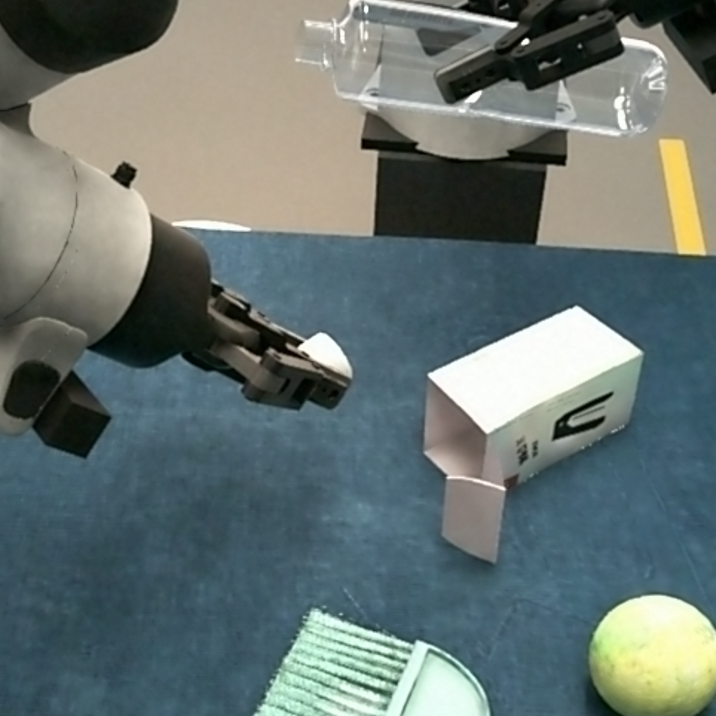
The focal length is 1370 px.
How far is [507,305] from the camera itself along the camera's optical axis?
982mm

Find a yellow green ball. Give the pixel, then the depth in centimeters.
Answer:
(666, 646), 67.4 centimeters

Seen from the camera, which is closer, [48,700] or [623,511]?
[48,700]

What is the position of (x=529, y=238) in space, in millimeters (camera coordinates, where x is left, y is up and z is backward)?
(-146, 102, -1170)

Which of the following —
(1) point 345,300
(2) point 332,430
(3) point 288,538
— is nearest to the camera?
(3) point 288,538

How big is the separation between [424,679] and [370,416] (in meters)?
0.212

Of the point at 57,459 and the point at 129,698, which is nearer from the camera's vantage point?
the point at 129,698

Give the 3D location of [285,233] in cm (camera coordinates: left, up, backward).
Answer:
(5.5, 9.5, -104.1)

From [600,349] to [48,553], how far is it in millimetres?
357

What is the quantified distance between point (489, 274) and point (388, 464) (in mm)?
217

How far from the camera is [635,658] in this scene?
67.6cm

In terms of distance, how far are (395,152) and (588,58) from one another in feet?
1.242

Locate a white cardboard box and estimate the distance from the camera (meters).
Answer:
(499, 409), 0.804 meters

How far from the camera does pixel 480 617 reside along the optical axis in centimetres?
76.2

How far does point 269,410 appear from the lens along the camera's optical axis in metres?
0.886

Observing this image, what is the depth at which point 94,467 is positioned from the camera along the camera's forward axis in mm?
841

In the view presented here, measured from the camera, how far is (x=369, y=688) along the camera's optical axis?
719 millimetres

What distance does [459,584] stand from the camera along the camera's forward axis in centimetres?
78.0

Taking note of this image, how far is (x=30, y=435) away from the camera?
0.861 metres
